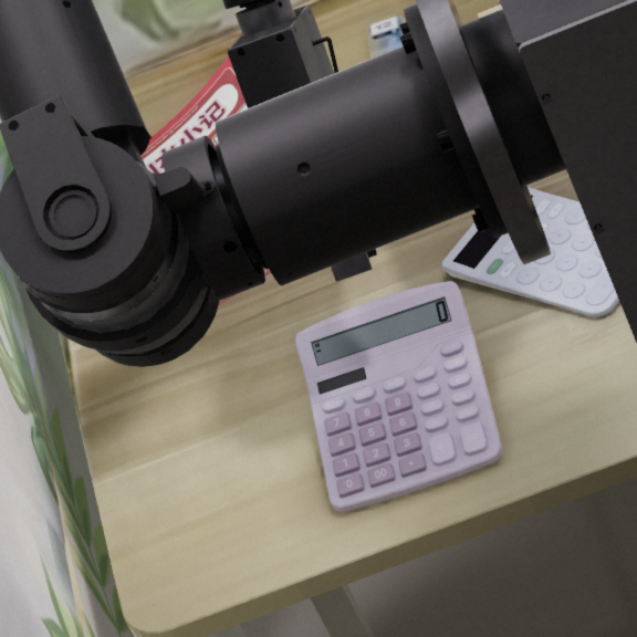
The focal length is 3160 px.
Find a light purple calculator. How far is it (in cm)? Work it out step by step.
Location: (406, 352)
Edges: (313, 416), (483, 373)
Size in the image = sqrt((483 - 313)^2 + (416 - 373)^2) = 175 px
Real size ≈ 11.8 cm
Distance from the camera = focal length * real size / size in the image = 3160 * 11.8 / 175 = 213.1 cm
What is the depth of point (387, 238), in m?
1.645
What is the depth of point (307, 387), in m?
2.133
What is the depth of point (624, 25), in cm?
152.2
